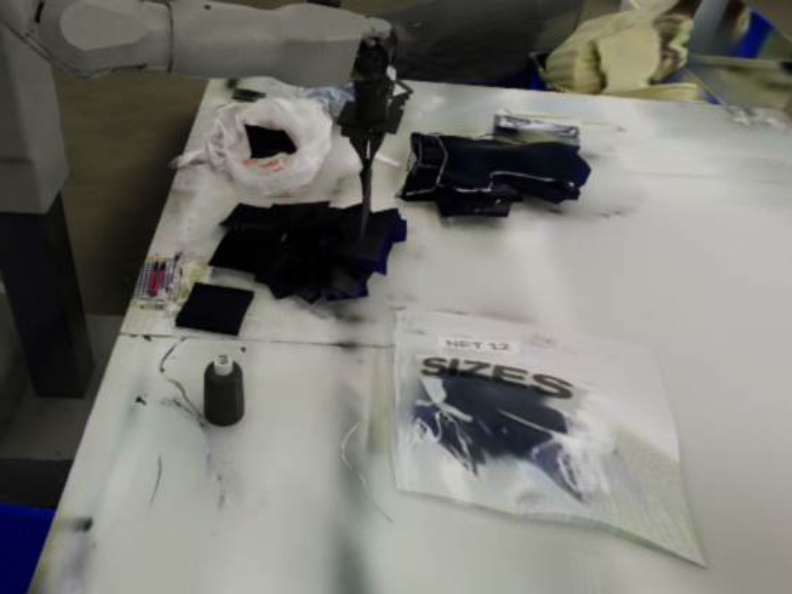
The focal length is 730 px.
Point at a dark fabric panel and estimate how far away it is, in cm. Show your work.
Position in the image: (471, 156)
Opposite edges: (443, 161), (587, 164)
Apparent size = sqrt((587 - 443)**2 + (164 - 161)**2) = 144 px
Physical size ~ 33.3 cm
Depth = focal length * physical size / apparent size = 730 * 33.3 / 144 = 168.8 cm
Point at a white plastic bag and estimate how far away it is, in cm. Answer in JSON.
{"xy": [307, 137], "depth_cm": 170.8}
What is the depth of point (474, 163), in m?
1.620
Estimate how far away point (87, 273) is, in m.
2.565
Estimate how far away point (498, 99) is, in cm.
206.9
